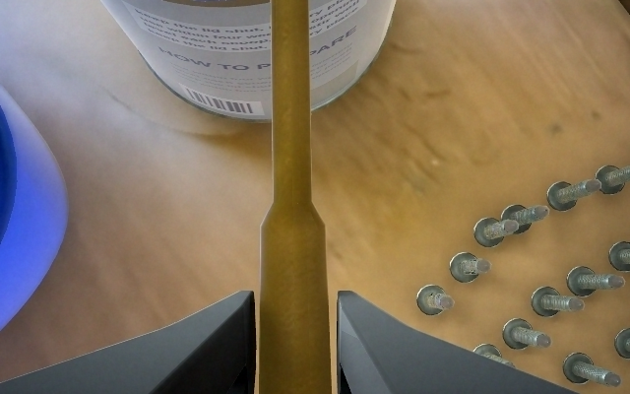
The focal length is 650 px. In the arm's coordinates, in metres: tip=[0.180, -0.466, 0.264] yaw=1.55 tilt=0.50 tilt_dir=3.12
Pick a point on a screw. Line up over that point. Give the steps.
Screw: at (578, 282)
Where the gripper would land: (307, 297)
Error right in the picture ~ 0.121 m
Error up in the picture ~ 0.008 m
Picture right, in the arm's axes = (cos(yaw), sin(yaw)) = (cos(1.55), sin(1.55)) = (0.021, 1.000)
Picture up, in the arm's axes = (-sin(yaw), cos(yaw)) = (-1.000, 0.021)
Move = error right * picture right + error up * picture up = 0.121 * (0.021, 1.000) + 0.008 * (-1.000, 0.021) = (-0.005, 0.121) m
Target = tip + move = (0.180, -0.466) + (-0.005, 0.121) = (0.175, -0.345) m
Distance to move = sqrt((-0.005)**2 + 0.121**2) = 0.121 m
Lined up before the move (within 0.02 m)? 0.121 >= 0.02, so no
